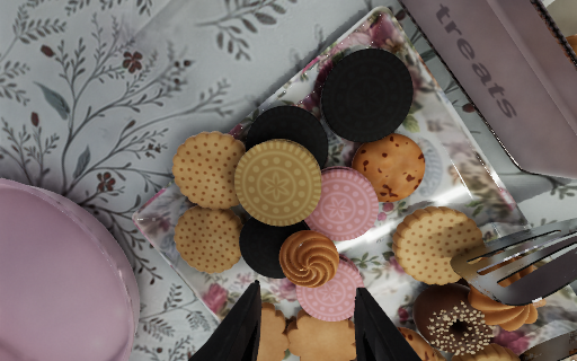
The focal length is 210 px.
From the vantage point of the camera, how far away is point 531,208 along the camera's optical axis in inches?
5.32

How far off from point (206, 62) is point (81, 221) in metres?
0.140

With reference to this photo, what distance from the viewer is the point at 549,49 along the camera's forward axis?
0.256 ft

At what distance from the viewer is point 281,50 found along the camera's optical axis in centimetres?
13.3

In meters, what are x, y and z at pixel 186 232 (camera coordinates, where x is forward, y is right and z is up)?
(0.150, -0.071, -0.037)

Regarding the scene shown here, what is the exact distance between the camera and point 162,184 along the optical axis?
0.523ft

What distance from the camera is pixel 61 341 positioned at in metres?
0.197

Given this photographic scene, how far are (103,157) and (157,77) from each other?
0.243 feet

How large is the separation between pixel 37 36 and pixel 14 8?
0.074 ft

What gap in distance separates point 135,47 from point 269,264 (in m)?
0.170

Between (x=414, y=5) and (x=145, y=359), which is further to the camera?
(x=145, y=359)

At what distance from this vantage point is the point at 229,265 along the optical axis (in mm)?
151

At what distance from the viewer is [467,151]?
124 millimetres

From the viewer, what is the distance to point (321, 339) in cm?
15.7

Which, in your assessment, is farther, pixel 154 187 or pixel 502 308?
pixel 154 187

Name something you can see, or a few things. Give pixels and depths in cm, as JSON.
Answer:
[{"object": "orange swirl cookie", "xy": [313, 263], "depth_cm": 12.9}, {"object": "yellow round cookie", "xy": [419, 257], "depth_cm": 13.5}, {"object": "brown cookie", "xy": [392, 161], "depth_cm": 12.4}, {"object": "black round cookie", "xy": [373, 105], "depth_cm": 11.8}]

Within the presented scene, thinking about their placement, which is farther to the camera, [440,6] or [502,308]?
[502,308]

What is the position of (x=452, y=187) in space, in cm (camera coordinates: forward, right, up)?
(13.5, 10.3, -0.5)
